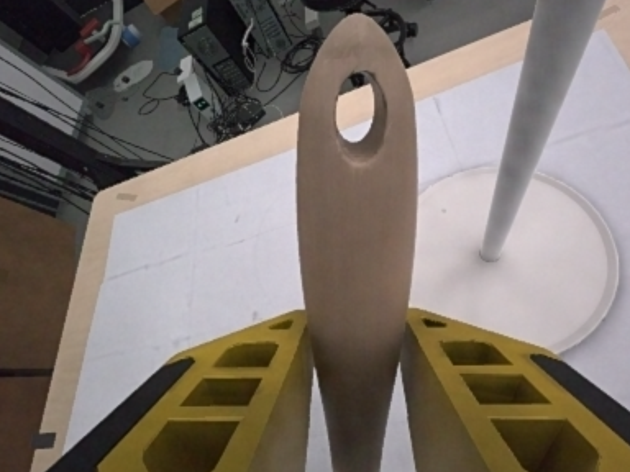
(1) pixel (294,43) further from lens than pixel (9,127)
Solution: yes
(2) closer to camera: pixel (473,38) or the slotted skimmer spoon @ (355,207)? Answer in a sentence.
Solution: Pixel (473,38) and the slotted skimmer spoon @ (355,207) differ in depth, and the closer of them is the slotted skimmer spoon @ (355,207).
(3) What's the camera depth reading for pixel (230,326)? In mm, please. Answer in a sentence.
Solution: Judging by eye, pixel (230,326) is 429 mm from the camera.
